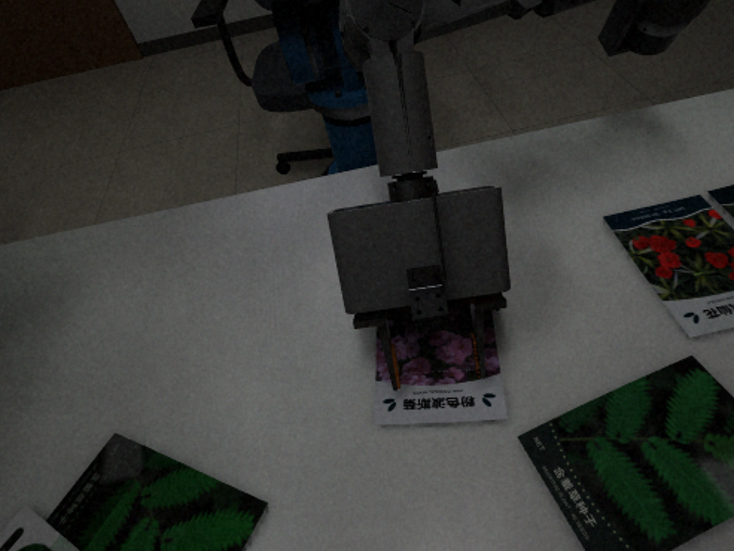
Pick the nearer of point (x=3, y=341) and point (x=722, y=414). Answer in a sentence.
Weighing point (x=3, y=341) against point (x=722, y=414) for camera distance, the nearer is point (x=722, y=414).
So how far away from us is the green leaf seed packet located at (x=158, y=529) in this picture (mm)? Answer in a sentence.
The depth at the green leaf seed packet located at (x=158, y=529) is 374 mm.
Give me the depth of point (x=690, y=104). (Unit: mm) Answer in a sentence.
Relative to the camera, point (x=690, y=104) sits at a depth of 625 mm.
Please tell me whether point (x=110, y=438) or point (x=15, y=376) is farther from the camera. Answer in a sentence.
Comparing how far point (x=110, y=438) and point (x=15, y=376) are from the camera, the farther is point (x=15, y=376).
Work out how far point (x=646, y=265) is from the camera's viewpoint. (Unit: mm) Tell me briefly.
Point (x=646, y=265) lies at roughly 454 mm from the camera.
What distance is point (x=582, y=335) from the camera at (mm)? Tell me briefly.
Judging by eye, point (x=582, y=335) is 420 mm from the camera.
